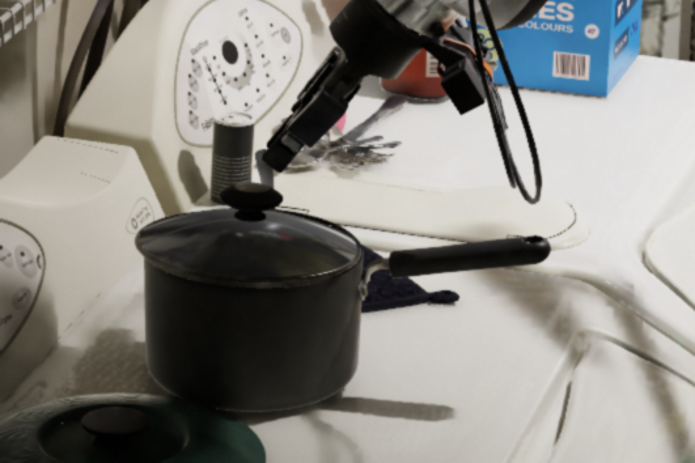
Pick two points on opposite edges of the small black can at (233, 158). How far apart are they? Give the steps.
Physical size ≈ 4.0 cm
Endpoints: (212, 157), (252, 159)
Size in the image = √((252 - 212)² + (159 - 157)²) = 40 px
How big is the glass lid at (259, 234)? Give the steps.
Physical size ≈ 18.4 cm
Endpoints: (136, 234), (349, 234)
Size in the image = 349 - 136 = 213 px
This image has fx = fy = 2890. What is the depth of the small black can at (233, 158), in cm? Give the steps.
Distance = focal length · physical size / size in the image = 2890 · 4.0 / 40 = 289.0 cm
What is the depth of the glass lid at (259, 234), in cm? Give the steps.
Distance = focal length · physical size / size in the image = 2890 · 18.4 / 213 = 249.7 cm
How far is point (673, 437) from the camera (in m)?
2.58
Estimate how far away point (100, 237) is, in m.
2.68
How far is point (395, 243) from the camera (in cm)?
280.5
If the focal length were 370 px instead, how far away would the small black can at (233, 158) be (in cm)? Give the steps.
Distance = focal length · physical size / size in the image = 370 · 4.0 / 40 = 37.0 cm
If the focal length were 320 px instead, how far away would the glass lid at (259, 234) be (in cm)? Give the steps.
Distance = focal length · physical size / size in the image = 320 · 18.4 / 213 = 27.6 cm
